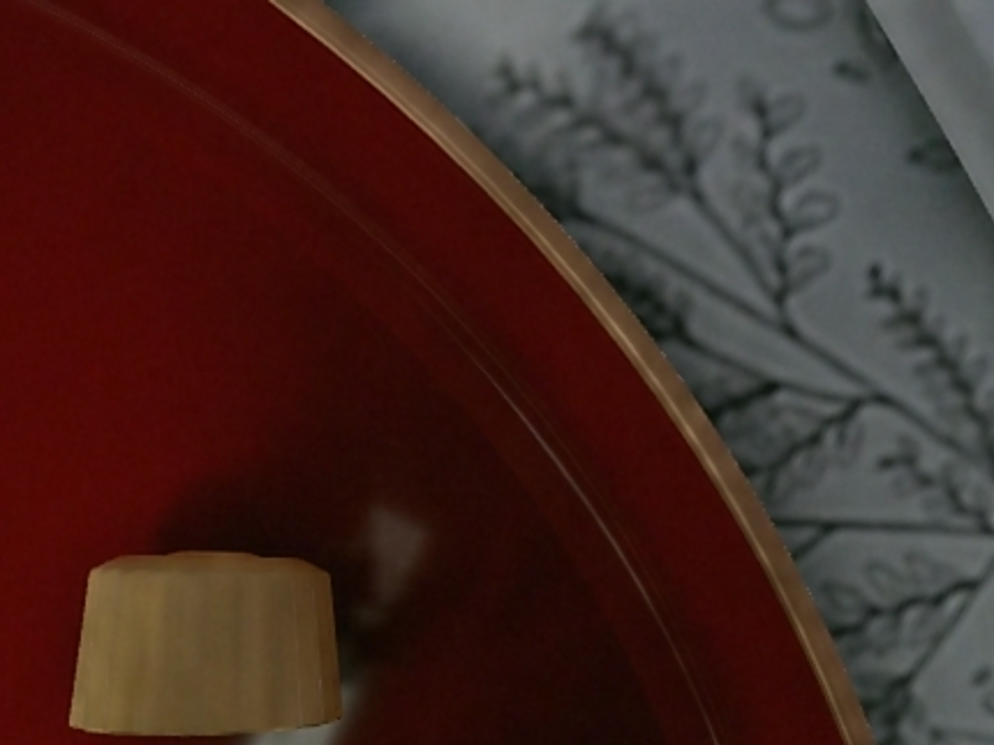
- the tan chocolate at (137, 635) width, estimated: 0.024m.
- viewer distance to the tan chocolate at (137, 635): 0.121m.
